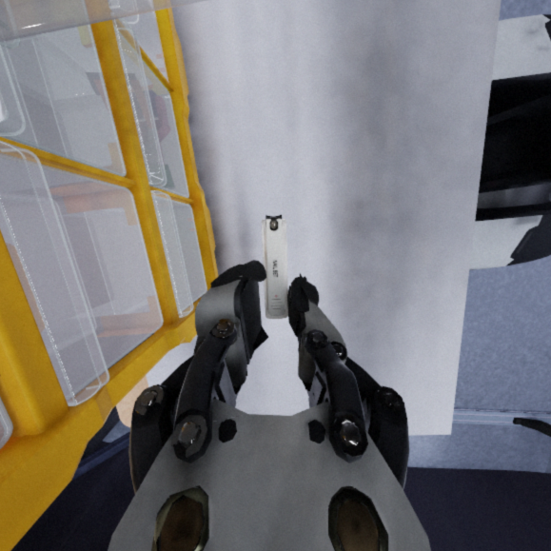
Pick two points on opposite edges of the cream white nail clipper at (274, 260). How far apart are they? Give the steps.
Actual span ≈ 6.6 cm
Opposite edges: (274, 216), (276, 318)
Span in pixels = √((276 − 274)² + (318 − 216)²) = 102 px
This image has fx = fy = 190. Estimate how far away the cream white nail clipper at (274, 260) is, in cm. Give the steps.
Distance = focal length × actual span ÷ span in pixels = 190 × 6.6 ÷ 102 = 12.3 cm
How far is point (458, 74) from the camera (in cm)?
22.2
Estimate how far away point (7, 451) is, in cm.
7.4
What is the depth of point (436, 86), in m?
0.225
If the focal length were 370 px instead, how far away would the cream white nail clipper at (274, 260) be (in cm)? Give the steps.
Distance = focal length × actual span ÷ span in pixels = 370 × 6.6 ÷ 102 = 23.9 cm
